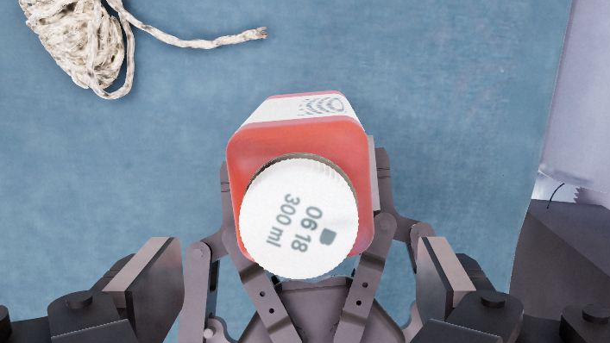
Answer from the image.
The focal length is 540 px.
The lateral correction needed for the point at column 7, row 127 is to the left.
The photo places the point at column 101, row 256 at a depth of 422 mm.
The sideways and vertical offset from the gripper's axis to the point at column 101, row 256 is 170 mm left and 100 mm down.
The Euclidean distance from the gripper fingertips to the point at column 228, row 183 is 122 mm.
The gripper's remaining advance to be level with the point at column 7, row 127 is 247 mm.
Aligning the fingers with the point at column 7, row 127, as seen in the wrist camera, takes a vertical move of 2 mm up.
